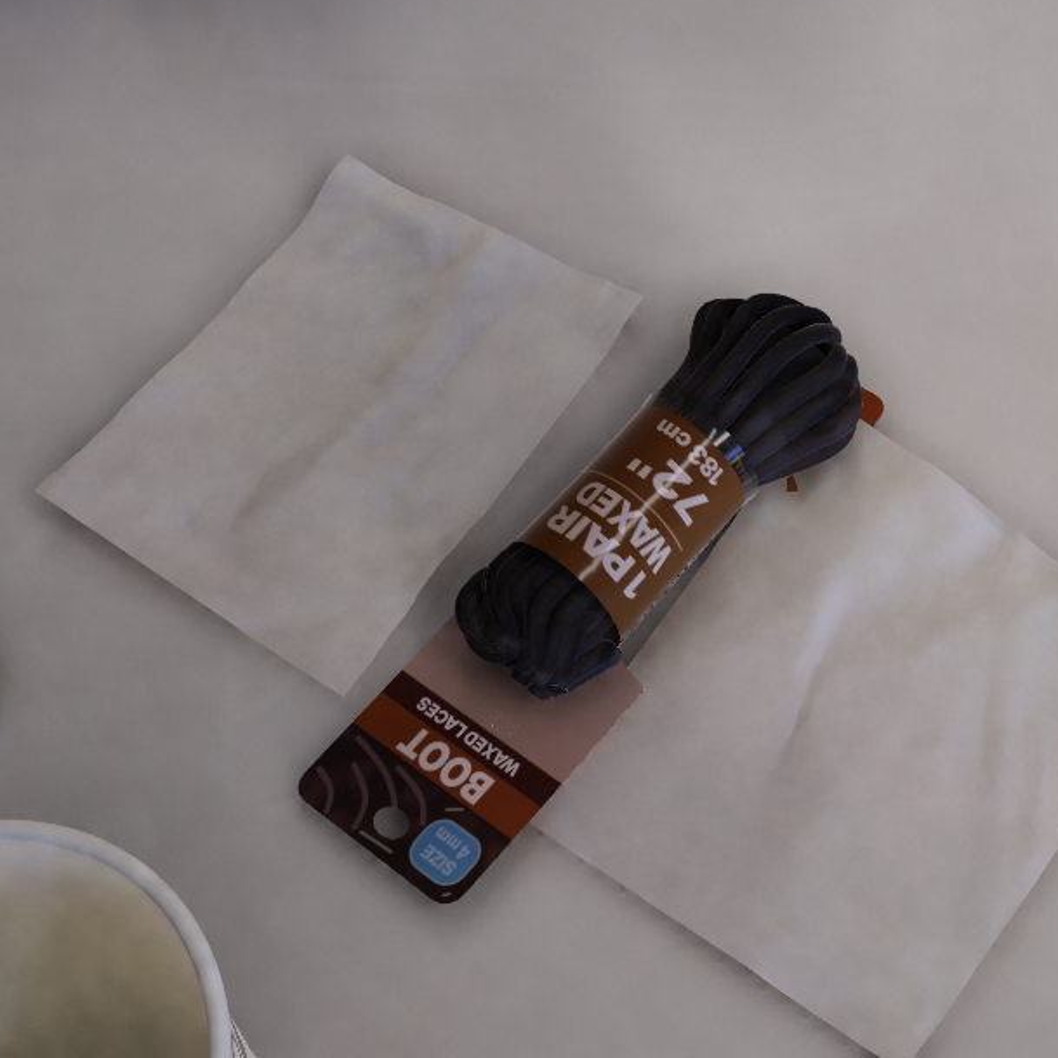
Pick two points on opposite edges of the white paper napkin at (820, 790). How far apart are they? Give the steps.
Physical size ≈ 11.0 cm
Edges: (714, 945), (1005, 524)
Apparent size = √((1005 − 714)² + (945 − 524)²) = 512 px
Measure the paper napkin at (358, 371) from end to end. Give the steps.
Physical size ≈ 11.4 cm
Edges: (189, 594), (475, 220)
Apparent size = √((475 − 189)² + (594 − 220)²) = 471 px
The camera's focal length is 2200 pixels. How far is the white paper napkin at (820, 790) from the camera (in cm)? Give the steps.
Distance from the camera = focal length × physical size / apparent size = 2200 × 11.0 / 512 = 47.3 cm
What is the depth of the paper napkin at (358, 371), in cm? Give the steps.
Distance from the camera = focal length × physical size / apparent size = 2200 × 11.4 / 471 = 53.2 cm
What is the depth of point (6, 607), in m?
0.50
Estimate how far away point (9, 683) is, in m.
0.49
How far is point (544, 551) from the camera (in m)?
0.45
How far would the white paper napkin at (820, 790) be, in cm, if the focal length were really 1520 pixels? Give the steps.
Distance from the camera = focal length × physical size / apparent size = 1520 × 11.0 / 512 = 32.7 cm
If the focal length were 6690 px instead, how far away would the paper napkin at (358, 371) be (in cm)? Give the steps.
Distance from the camera = focal length × physical size / apparent size = 6690 × 11.4 / 471 = 161.9 cm
